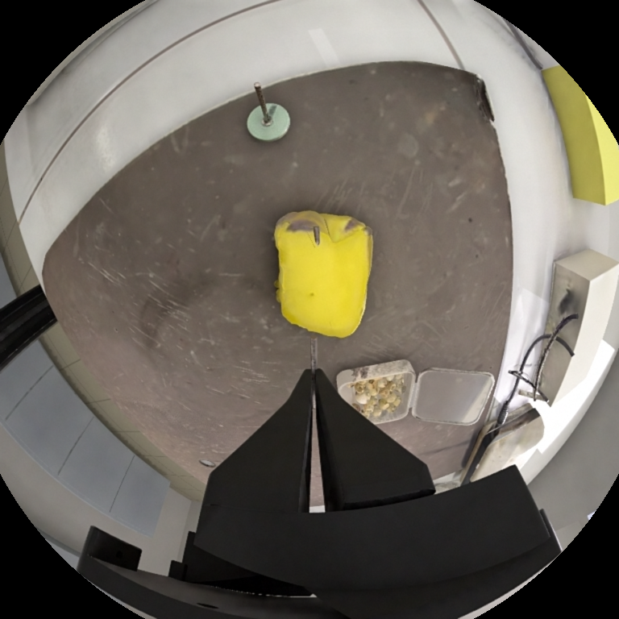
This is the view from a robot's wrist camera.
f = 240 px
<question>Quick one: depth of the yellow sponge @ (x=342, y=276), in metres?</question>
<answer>0.12 metres.</answer>
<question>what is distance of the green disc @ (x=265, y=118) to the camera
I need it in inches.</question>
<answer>4 inches.</answer>
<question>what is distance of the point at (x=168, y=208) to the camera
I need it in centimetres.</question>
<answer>12 centimetres.</answer>
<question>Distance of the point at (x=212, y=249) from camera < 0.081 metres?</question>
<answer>Nope.</answer>
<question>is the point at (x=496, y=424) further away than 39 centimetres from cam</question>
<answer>Nope.</answer>
